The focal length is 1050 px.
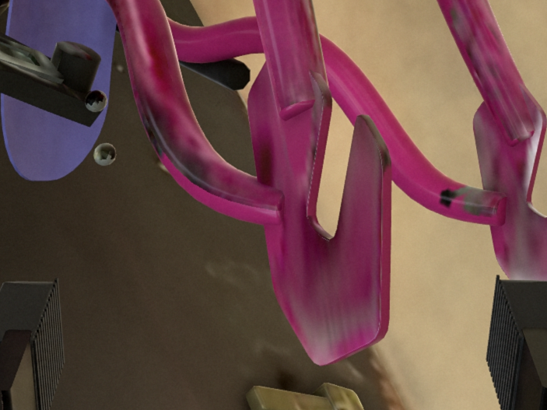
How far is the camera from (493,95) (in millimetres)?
368

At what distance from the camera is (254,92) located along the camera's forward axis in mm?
294

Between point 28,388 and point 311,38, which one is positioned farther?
point 311,38

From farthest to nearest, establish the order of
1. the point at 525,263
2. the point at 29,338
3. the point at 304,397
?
the point at 304,397
the point at 525,263
the point at 29,338

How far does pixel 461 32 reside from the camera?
0.373 meters

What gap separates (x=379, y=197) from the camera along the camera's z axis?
26.5 centimetres

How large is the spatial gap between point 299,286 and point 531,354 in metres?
0.136

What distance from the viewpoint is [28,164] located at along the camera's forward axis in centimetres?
46.6

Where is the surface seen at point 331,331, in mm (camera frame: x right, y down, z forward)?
(15, 33, 277)

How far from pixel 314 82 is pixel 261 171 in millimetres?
31

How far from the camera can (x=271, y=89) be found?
0.290m

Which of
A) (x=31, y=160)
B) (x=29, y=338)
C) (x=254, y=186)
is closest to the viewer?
(x=29, y=338)

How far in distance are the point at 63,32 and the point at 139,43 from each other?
0.515 feet

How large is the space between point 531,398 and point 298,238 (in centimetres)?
13.7

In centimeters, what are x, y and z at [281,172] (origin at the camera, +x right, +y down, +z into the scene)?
(0.2, -0.9, 28.8)

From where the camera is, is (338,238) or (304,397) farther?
(304,397)

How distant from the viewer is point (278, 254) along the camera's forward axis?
28.9 centimetres

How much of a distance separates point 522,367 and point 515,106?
221 mm

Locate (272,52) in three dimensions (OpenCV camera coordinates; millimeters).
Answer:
(0, -42, 284)

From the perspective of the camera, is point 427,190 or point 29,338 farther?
point 427,190

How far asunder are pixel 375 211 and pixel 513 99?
121mm

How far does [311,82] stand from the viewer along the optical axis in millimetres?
279

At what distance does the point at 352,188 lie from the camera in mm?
271
